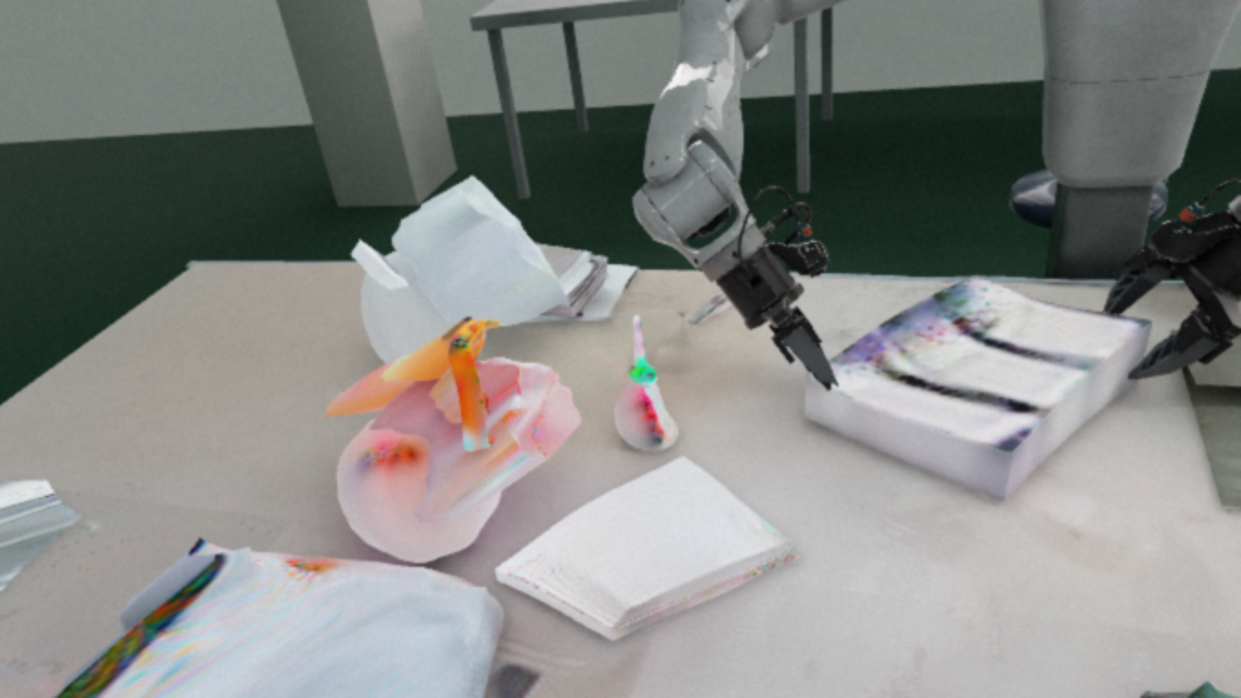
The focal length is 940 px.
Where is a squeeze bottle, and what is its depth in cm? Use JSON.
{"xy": [640, 431], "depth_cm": 104.4}
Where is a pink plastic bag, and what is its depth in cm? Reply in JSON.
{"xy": [387, 474], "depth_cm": 90.9}
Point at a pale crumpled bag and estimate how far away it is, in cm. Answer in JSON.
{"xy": [427, 268], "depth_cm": 117.7}
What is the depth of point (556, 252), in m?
1.421
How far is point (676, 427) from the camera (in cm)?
108.5
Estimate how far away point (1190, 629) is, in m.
0.748
